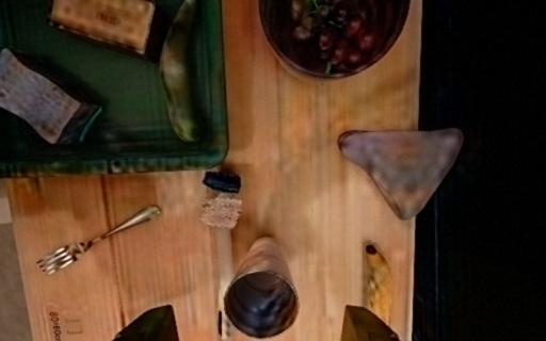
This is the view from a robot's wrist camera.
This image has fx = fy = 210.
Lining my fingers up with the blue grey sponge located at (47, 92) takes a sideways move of 26 centimeters left.
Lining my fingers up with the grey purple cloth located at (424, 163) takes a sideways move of 21 centimeters right.
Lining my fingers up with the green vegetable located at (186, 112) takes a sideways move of 10 centimeters left.
